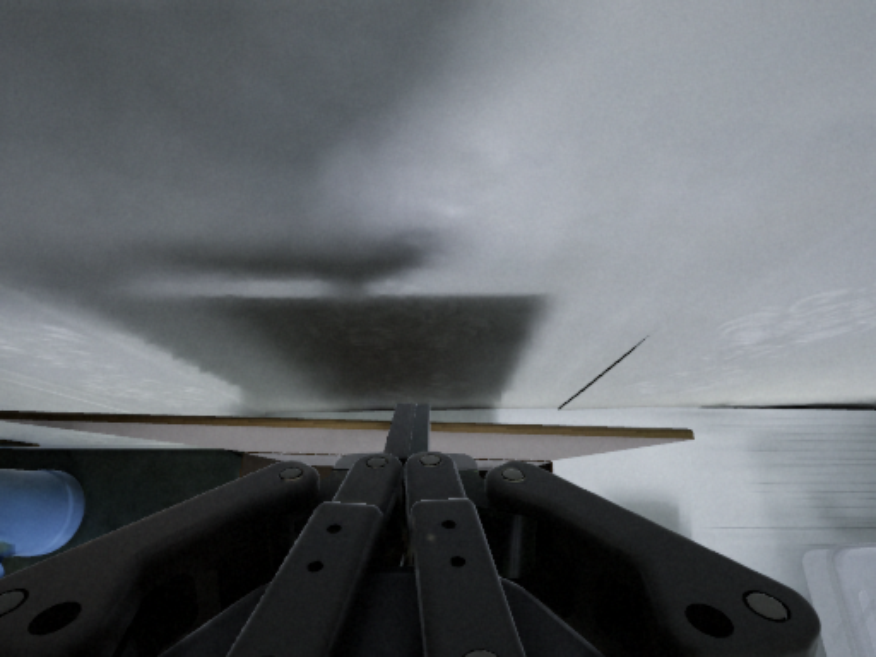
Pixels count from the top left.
Right now, the spot at (532, 355) is 23.5 centimeters from the gripper tips.
Right now, the spot at (397, 189) is 8.5 centimeters from the gripper tips.
Right now, the spot at (112, 178) is 13.4 centimeters from the gripper tips.
